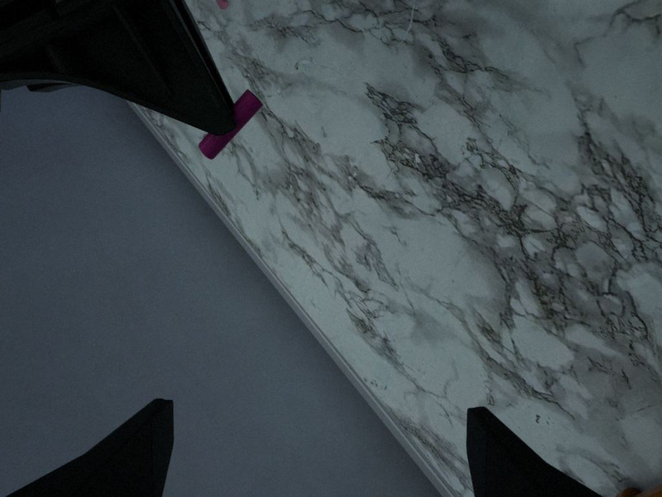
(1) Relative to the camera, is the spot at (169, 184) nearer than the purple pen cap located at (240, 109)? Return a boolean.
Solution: False
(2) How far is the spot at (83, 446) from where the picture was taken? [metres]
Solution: About 0.474 m.
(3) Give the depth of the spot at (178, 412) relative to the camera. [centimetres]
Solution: About 52.9 cm.
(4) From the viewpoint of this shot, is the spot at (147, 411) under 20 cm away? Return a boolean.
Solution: True
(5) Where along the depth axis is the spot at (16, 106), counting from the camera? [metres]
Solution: About 0.761 m.
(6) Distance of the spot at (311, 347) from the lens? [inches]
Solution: About 25.6 in.
